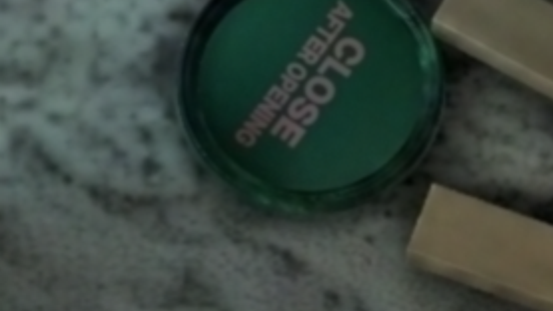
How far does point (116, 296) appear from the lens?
163.3 cm

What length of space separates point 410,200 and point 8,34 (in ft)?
0.465

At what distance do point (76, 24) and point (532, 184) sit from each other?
15.7cm

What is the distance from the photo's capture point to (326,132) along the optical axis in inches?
64.79

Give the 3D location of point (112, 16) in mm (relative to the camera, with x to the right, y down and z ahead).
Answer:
(-53, -45, 1664)

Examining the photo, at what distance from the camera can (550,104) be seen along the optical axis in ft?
5.423

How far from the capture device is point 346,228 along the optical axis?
1640 millimetres

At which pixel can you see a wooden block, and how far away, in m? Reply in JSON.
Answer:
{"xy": [448, 248], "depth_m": 1.622}

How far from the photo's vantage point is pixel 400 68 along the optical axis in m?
1.653

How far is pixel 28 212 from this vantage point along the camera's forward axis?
64.65 inches

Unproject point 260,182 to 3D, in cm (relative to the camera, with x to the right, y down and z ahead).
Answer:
(-0.5, 0.9, 164.0)

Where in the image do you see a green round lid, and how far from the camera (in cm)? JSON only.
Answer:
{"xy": [322, 138], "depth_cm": 164.5}

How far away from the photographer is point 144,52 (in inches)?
65.34

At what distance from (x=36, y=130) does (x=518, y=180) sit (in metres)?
0.156

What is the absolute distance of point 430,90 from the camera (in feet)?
5.408
